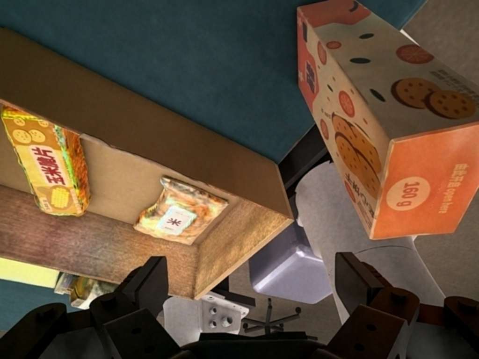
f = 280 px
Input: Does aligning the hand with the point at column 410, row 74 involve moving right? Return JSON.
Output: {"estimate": true}
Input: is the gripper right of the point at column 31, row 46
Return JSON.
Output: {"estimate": true}
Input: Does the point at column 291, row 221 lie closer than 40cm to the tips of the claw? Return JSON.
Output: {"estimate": true}
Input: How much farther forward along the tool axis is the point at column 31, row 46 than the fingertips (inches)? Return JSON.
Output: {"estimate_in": 6.0}
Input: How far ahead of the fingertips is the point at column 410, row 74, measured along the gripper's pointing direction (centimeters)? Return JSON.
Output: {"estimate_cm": 1.8}
